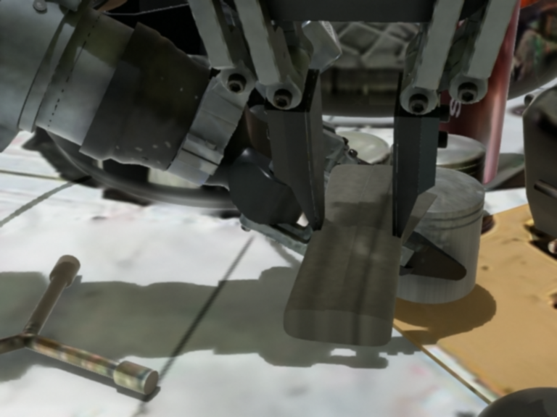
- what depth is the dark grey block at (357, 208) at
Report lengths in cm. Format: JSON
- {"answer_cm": 29.0}
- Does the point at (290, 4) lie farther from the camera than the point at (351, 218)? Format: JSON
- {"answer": false}
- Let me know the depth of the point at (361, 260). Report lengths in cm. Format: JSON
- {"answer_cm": 25.9}
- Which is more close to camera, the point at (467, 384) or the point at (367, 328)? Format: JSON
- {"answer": "point at (367, 328)"}
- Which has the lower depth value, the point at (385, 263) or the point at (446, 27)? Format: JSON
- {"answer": "point at (446, 27)"}
